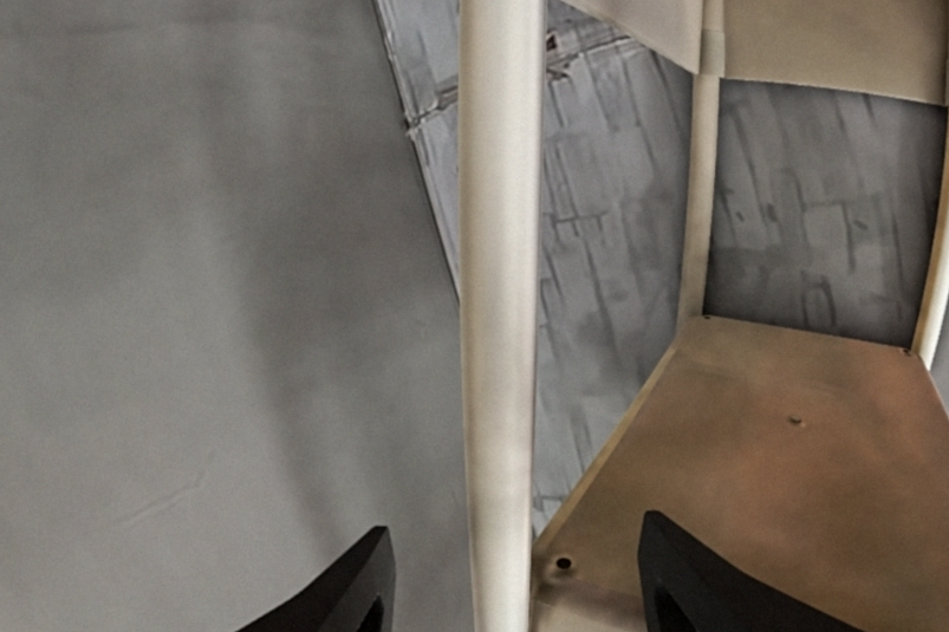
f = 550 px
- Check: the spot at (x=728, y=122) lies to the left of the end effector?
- no
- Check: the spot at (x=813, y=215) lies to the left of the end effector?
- no
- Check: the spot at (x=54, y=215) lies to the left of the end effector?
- yes
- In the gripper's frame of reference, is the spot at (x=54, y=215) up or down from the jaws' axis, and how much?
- up: 0.061 metres
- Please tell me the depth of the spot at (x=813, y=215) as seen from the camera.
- around 0.298 metres
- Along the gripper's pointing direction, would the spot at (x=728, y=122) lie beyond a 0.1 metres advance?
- yes
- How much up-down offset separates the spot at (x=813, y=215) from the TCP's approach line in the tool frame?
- up: 0.034 metres
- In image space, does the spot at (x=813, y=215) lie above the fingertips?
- yes
